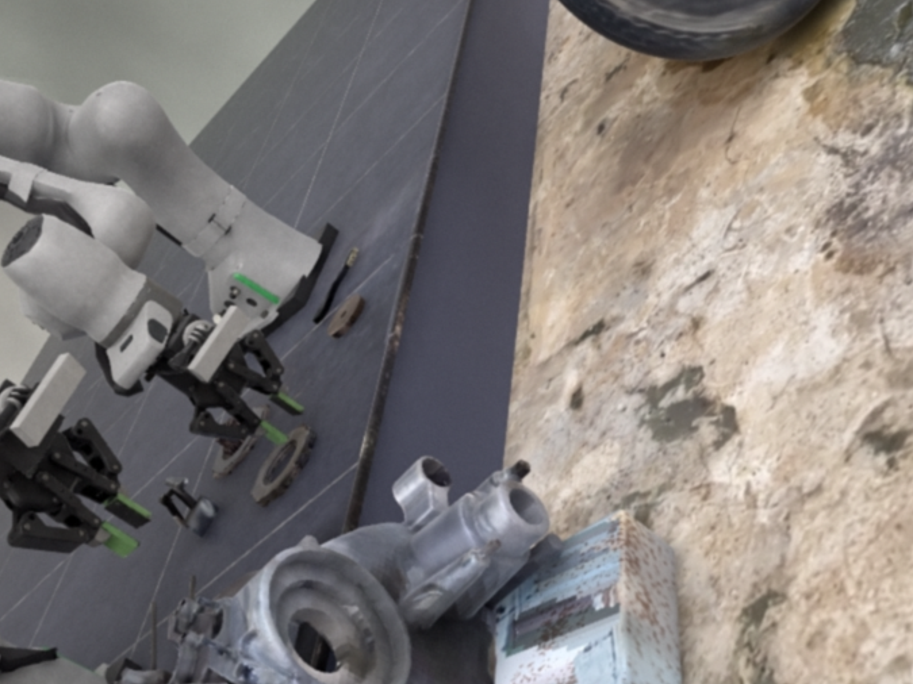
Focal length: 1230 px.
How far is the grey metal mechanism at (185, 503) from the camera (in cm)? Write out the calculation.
Physical size ~ 6.4 cm
Edge pixels: (169, 489), (209, 524)
Apparent size = sqrt((209 - 169)**2 + (524 - 489)**2) = 53 px
Distance from the camera = focal length * physical size / apparent size = 1230 * 6.4 / 53 = 148.5 cm
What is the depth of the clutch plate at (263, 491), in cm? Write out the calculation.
Physical size ~ 10.0 cm
Edge pixels: (253, 497), (308, 428)
Apparent size = sqrt((308 - 253)**2 + (497 - 428)**2) = 88 px
Distance from the camera = focal length * physical size / apparent size = 1230 * 10.0 / 88 = 139.8 cm
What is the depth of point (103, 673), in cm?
136.5
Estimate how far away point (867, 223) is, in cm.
109.8
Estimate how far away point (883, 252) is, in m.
1.052
